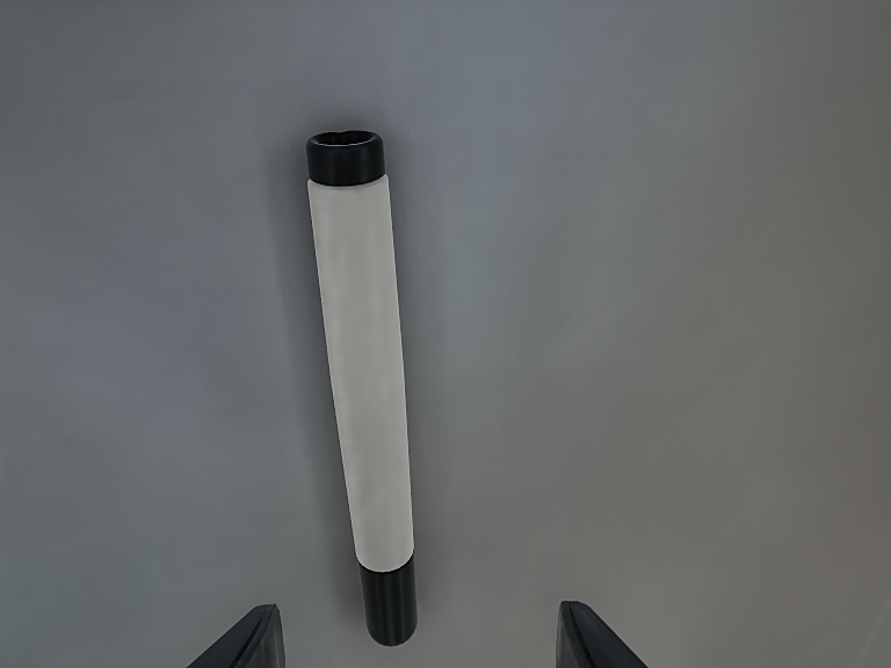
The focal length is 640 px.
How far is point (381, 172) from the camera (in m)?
0.08
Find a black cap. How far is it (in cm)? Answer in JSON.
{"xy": [398, 597], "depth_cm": 12.0}
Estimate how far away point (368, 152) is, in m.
0.08
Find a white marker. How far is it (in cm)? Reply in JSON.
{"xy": [337, 191], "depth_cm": 8.0}
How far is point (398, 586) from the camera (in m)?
0.12
